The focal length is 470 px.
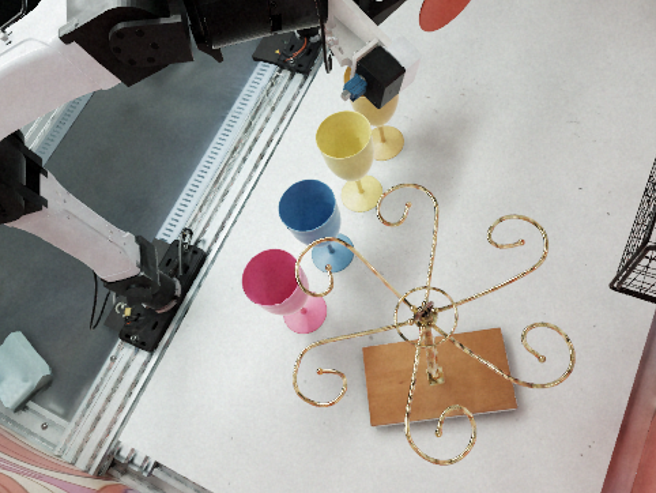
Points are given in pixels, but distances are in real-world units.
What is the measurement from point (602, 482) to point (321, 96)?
0.811 meters

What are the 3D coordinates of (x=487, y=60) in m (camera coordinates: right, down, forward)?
(0.302, -0.344, 0.908)

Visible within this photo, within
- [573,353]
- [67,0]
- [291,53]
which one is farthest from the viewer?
[291,53]

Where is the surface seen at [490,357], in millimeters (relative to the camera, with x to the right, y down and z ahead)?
(239, 162, 662)

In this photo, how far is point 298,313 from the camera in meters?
0.777

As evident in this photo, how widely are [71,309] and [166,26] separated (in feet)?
2.260

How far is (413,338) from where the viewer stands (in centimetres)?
72.2

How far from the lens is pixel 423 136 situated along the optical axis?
0.871 metres

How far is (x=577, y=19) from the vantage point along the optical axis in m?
0.900

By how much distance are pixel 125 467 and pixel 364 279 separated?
51.8 cm

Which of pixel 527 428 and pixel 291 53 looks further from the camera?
pixel 291 53

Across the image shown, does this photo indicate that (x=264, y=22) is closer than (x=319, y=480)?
Yes

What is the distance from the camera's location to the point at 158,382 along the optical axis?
0.792m

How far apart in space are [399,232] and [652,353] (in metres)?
0.425

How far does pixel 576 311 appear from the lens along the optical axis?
681mm

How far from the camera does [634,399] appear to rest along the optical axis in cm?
62.4

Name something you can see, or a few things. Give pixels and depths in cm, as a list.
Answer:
- red wine glass (441, 10): 44.1 cm
- blue wine glass (317, 213): 75.0 cm
- black wire basket (655, 210): 27.9 cm
- pale blue block (10, 364): 86.2 cm
- wine glass rack (479, 383): 65.0 cm
- yellow wine glass (335, 131): 75.4 cm

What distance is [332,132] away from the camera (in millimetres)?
753
